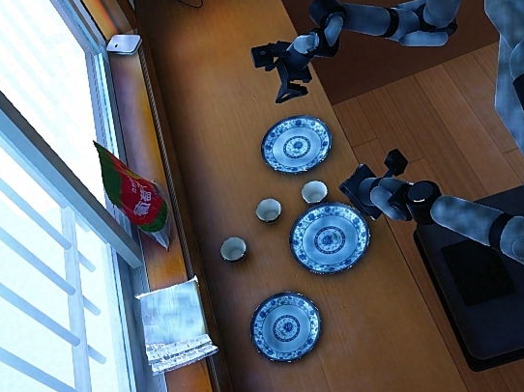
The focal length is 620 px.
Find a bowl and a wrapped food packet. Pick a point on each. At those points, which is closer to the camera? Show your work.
Bowl: pixel (314, 188), depth ≈ 146.2 cm
Wrapped food packet: pixel (166, 339), depth ≈ 120.9 cm
Depths: 120.9 < 146.2
Answer: wrapped food packet
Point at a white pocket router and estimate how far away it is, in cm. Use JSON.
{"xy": [114, 46], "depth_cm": 179.8}
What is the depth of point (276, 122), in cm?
162.3
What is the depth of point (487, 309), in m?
1.764
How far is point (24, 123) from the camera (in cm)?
100.9
